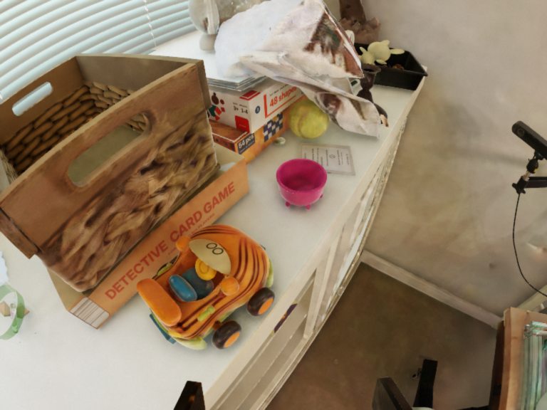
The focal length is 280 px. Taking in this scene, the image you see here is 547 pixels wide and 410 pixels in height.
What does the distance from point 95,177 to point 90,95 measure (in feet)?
1.014

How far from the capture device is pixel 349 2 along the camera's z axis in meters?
0.612

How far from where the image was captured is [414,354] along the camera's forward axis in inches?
43.55

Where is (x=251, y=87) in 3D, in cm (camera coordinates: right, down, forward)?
(-2.8, -14.8, 33.0)

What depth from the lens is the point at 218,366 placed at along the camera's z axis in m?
0.215

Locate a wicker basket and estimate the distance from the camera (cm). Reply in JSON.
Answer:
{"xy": [102, 192], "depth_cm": 17.3}

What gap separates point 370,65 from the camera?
1.376 ft

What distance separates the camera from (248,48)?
0.288m

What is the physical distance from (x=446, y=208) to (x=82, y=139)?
3.684 ft

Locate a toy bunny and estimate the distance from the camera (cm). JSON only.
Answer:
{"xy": [381, 51], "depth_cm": 57.6}

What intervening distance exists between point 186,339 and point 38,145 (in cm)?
37.7

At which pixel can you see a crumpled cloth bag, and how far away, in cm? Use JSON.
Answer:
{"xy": [299, 36], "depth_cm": 28.0}

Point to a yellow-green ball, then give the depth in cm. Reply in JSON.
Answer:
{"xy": [301, 117], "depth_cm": 37.7}

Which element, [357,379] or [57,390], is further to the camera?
[357,379]

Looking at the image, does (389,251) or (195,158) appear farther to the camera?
(389,251)

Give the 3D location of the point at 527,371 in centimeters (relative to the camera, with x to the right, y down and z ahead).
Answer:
(61.8, 40.6, 39.0)

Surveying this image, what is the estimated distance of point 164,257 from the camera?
275mm

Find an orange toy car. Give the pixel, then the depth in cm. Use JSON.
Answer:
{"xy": [179, 311], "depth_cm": 19.0}

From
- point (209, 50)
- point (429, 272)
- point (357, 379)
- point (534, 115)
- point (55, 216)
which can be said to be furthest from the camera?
point (429, 272)

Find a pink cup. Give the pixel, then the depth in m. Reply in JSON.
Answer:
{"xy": [310, 180], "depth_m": 0.348}

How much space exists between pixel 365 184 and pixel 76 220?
0.372 meters

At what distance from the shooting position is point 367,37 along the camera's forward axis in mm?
634

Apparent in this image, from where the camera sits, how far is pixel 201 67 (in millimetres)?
204
